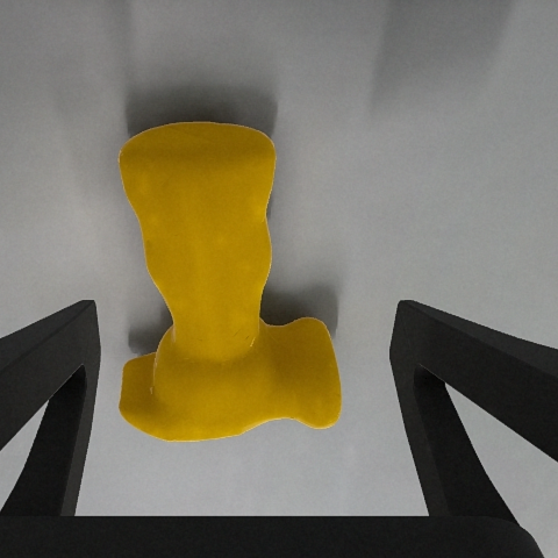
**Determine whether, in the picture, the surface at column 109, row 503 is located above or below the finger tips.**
The surface at column 109, row 503 appears below the finger tips in the picture.

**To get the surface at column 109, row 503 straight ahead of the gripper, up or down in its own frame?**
It's down in the gripper's frame.

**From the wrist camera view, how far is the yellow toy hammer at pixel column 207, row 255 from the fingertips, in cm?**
Close to 4.1 cm.

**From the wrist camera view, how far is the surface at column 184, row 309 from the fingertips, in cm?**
Close to 5.3 cm.

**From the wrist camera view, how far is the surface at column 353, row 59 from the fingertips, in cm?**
Close to 8.0 cm.

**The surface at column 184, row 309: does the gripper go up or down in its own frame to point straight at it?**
You'd move down.

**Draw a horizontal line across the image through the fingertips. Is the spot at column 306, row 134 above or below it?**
In the image, the spot at column 306, row 134 is above the fingertips.

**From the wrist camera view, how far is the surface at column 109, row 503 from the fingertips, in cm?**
Close to 22.0 cm.

